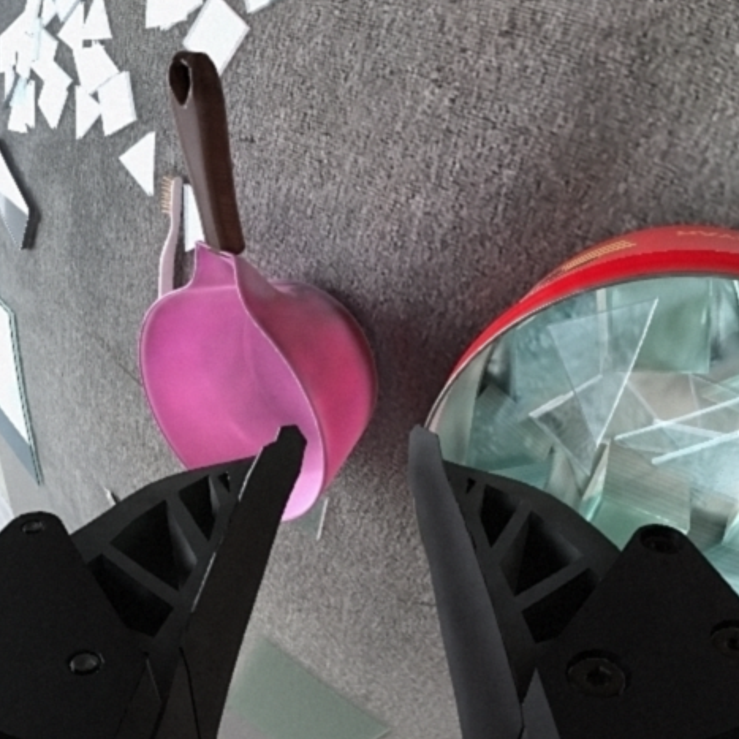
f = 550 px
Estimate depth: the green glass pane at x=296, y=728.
It's 27.5 inches away.
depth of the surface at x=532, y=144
10.6 inches.
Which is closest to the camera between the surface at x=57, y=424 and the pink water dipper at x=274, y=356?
The pink water dipper at x=274, y=356 is in front.
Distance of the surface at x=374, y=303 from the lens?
Its depth is about 14.2 inches.
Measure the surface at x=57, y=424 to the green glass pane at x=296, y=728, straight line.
Looks like 22.8 inches.
